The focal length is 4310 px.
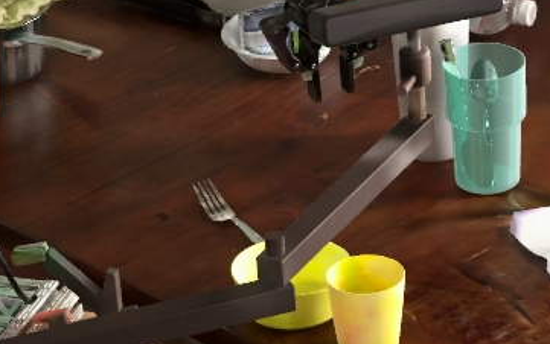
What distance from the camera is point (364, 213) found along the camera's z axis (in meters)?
4.444

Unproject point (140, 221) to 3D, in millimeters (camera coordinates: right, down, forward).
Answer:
(-138, 51, 4456)

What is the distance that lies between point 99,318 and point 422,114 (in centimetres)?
39.2

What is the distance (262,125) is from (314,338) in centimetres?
45.8

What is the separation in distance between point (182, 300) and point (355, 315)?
0.555 meters

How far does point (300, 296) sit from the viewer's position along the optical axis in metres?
4.206

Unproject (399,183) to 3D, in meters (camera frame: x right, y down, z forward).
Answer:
(0.130, 0.012, 4.498)

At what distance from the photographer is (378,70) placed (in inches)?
186.16

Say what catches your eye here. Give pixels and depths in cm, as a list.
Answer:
- yellow cup (364, 329): 415.1 cm
- teal cup (483, 105): 440.4 cm
- light green cloth (19, 11): 470.7 cm
- fork (239, 222): 441.9 cm

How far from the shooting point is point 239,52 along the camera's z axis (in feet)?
15.456

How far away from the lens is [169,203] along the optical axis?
448.7cm

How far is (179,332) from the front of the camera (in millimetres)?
3602

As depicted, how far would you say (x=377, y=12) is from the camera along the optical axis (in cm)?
373.8

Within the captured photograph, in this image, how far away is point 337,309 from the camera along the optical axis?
163.54 inches

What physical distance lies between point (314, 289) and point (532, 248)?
9.01 inches
